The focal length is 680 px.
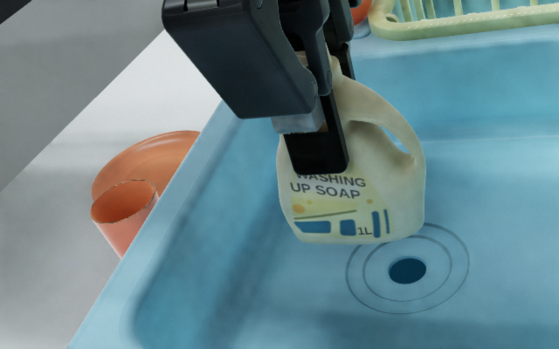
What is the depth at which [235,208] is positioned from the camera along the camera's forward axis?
339mm

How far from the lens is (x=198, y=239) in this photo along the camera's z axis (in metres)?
0.305

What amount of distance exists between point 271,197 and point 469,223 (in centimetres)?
10.8

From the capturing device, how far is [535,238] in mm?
306

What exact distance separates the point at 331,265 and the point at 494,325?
8.4 cm

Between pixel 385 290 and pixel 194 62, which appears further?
pixel 385 290

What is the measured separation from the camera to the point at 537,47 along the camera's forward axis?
1.092 feet

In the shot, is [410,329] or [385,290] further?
[385,290]

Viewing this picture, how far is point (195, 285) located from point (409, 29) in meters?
0.174

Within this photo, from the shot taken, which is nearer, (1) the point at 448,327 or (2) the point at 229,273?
(1) the point at 448,327

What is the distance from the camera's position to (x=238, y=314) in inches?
12.57

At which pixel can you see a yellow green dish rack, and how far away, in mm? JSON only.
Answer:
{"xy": [378, 14], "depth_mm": 381}

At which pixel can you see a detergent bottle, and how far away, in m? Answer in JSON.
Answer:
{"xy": [390, 186], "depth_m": 0.276}

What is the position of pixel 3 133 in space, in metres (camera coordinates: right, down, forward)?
(-0.607, -0.090, 1.507)

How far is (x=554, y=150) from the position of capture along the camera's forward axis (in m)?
0.348

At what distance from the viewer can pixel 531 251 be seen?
301mm

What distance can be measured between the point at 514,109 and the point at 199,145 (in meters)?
0.165

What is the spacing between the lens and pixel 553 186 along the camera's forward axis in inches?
12.94

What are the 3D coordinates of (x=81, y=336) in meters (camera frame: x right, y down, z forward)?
(-0.074, 0.060, 0.254)
